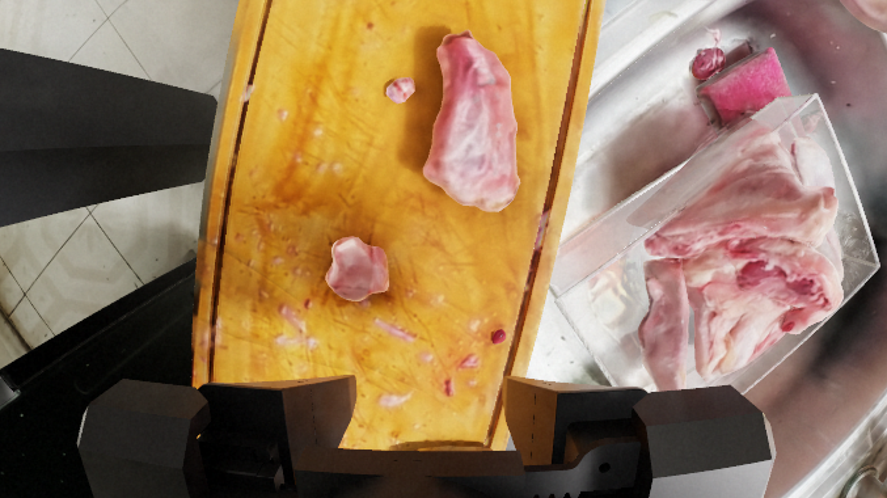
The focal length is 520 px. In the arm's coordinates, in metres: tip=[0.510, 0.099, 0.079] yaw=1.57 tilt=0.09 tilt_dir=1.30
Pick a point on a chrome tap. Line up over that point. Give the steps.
Chrome tap: pixel (871, 496)
Going straight down, the gripper lands at: (423, 336)
Error right in the image ≈ 0.369 m
Error up in the image ≈ -0.173 m
Image right, in the arm's axes = (cos(yaw), sin(yaw)) = (cos(1.57), sin(1.57)) = (0.001, 1.000)
Image up, in the arm's axes = (-sin(yaw), cos(yaw)) = (-1.000, 0.001)
Move = error right × image right + error up × image up = 0.369 × (0.001, 1.000) + (-0.173) × (-1.000, 0.001) = (0.173, 0.369) m
Target = tip + move = (0.510, 0.099) + (0.173, 0.369) = (0.683, 0.468) m
Length of the move = √(0.173² + 0.369²) = 0.408 m
Lined up to begin with (within 0.02 m)? 0.408 ≥ 0.02, so no
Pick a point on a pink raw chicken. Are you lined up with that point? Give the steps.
Pink raw chicken: pixel (754, 247)
Going straight down, the gripper lands at: (423, 336)
Error right in the image ≈ 0.224 m
Error up in the image ≈ 0.034 m
Image right, in the arm's axes = (cos(yaw), sin(yaw)) = (cos(1.57), sin(1.57)) = (0.001, 1.000)
Image up, in the arm's axes = (-sin(yaw), cos(yaw)) = (-1.000, 0.001)
Move = error right × image right + error up × image up = 0.224 × (0.001, 1.000) + 0.034 × (-1.000, 0.001) = (-0.034, 0.224) m
Target = tip + move = (0.510, 0.099) + (-0.034, 0.224) = (0.476, 0.323) m
Length of the move = √((-0.034)² + 0.224²) = 0.227 m
Lined up (within 0.02 m)? 0.227 ≥ 0.02, so no
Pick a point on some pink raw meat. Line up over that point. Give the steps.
Pink raw meat: pixel (667, 333)
Going straight down, the gripper lands at: (423, 336)
Error right in the image ≈ 0.202 m
Error up in the image ≈ -0.052 m
Image right, in the arm's axes = (cos(yaw), sin(yaw)) = (cos(1.57), sin(1.57)) = (0.001, 1.000)
Image up, in the arm's axes = (-sin(yaw), cos(yaw)) = (-1.000, 0.001)
Move = error right × image right + error up × image up = 0.202 × (0.001, 1.000) + (-0.052) × (-1.000, 0.001) = (0.052, 0.202) m
Target = tip + move = (0.510, 0.099) + (0.052, 0.202) = (0.562, 0.301) m
Length of the move = √(0.052² + 0.202²) = 0.209 m
Lined up to begin with (within 0.02 m)? 0.209 ≥ 0.02, so no
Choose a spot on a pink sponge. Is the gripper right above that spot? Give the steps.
Pink sponge: pixel (747, 80)
Going straight down, the gripper lands at: (423, 336)
Error right in the image ≈ 0.269 m
Error up in the image ≈ 0.158 m
Image right, in the arm's axes = (cos(yaw), sin(yaw)) = (cos(1.57), sin(1.57)) = (0.001, 1.000)
Image up, in the arm's axes = (-sin(yaw), cos(yaw)) = (-1.000, 0.001)
Move = error right × image right + error up × image up = 0.269 × (0.001, 1.000) + 0.158 × (-1.000, 0.001) = (-0.158, 0.269) m
Target = tip + move = (0.510, 0.099) + (-0.158, 0.269) = (0.352, 0.368) m
Length of the move = √((-0.158)² + 0.269²) = 0.312 m
Lined up (within 0.02 m)? 0.312 ≥ 0.02, so no
